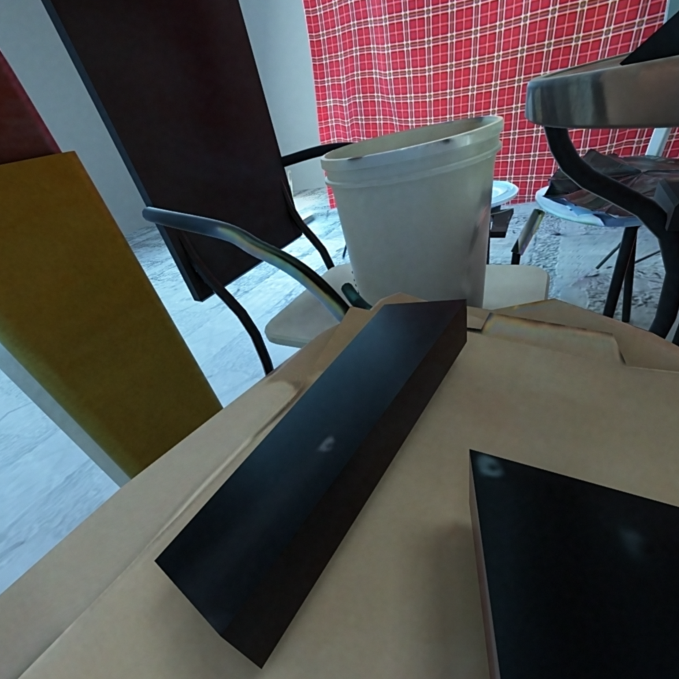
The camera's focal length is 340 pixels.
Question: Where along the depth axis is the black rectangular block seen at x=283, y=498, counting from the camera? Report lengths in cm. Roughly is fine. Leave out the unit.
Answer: 12

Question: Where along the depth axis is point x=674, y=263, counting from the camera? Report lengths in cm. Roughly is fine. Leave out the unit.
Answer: 40

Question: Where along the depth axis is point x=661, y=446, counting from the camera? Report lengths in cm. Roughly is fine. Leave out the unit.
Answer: 16

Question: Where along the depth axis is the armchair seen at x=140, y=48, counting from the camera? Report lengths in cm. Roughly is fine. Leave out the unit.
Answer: 53

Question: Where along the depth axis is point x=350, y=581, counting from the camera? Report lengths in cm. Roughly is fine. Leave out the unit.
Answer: 13

